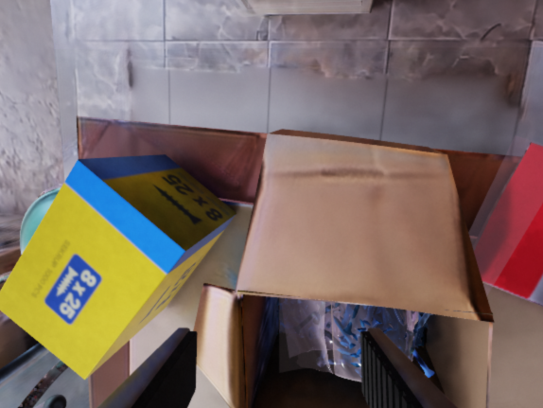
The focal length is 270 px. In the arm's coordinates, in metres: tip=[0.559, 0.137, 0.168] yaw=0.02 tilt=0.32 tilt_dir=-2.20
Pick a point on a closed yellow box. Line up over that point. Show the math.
Closed yellow box: pixel (166, 221)
Spot straight below the gripper: (301, 266)
Error right in the image: about -0.095 m
Error up in the image: about 0.023 m
Image right, in the arm's axes = (cos(yaw), sin(yaw)) = (cos(0.02), sin(0.02)) = (1.000, 0.020)
Image up, in the arm's axes = (-sin(yaw), cos(yaw)) = (-0.020, 1.000)
Move = error right * image right + error up * image up = -0.095 * (1.000, 0.020) + 0.023 * (-0.020, 1.000) = (-0.095, 0.021) m
New position = tip + move = (0.559, 0.137) + (-0.095, 0.021) = (0.464, 0.158) m
Length of the move = sqrt((-0.095)^2 + 0.021^2) = 0.097 m
Lined up before moving (within 0.02 m)? 0.097 >= 0.02, so no
